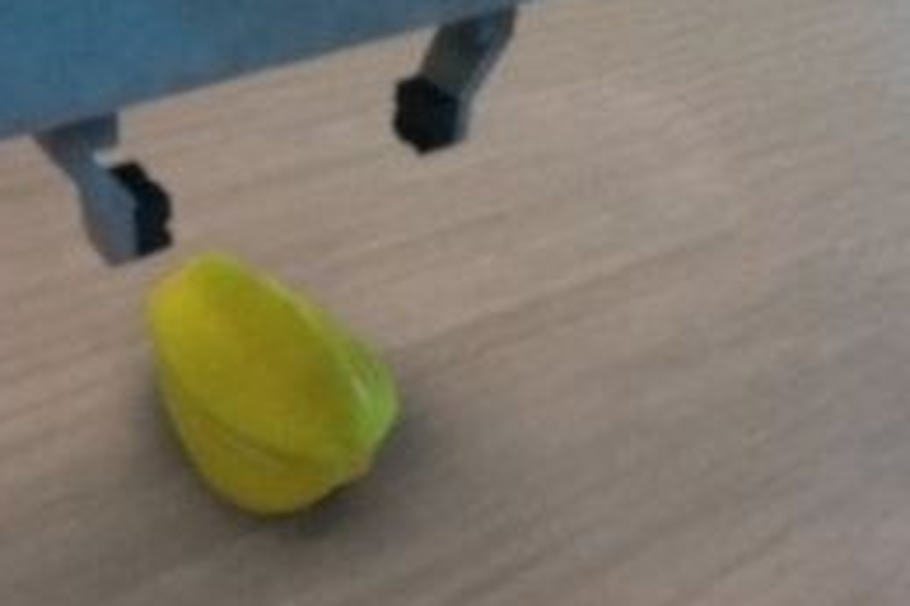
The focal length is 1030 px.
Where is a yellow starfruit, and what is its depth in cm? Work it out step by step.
Position in the image: (281, 390)
Opposite edges: (189, 451), (325, 315)
Span in the image = sqrt((325 - 189)^2 + (451 - 315)^2) = 192 px
Actual span ≈ 6.0 cm
Distance from the camera = focal length * actual span / span in the image = 1030 * 6.0 / 192 = 32.2 cm
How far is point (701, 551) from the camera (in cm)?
32.1
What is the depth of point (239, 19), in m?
0.212
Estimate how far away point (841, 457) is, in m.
0.361
